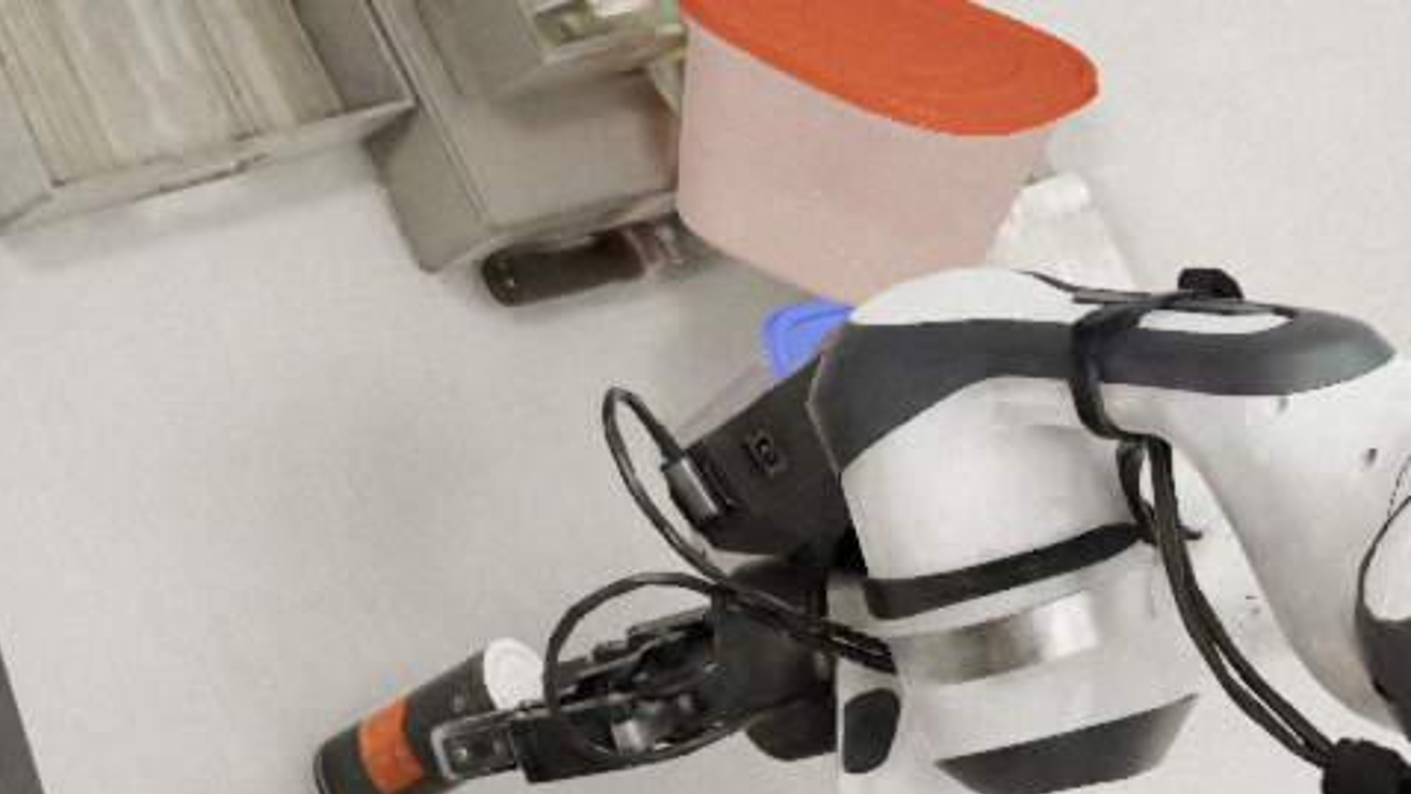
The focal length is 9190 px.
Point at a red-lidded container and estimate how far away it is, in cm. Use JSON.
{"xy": [851, 216], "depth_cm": 363.8}
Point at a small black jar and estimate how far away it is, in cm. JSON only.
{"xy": [382, 792], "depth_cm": 340.2}
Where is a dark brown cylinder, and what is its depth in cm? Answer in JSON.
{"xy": [609, 249], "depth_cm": 370.4}
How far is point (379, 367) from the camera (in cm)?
357.2
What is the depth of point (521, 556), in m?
3.59
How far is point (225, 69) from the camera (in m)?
3.57
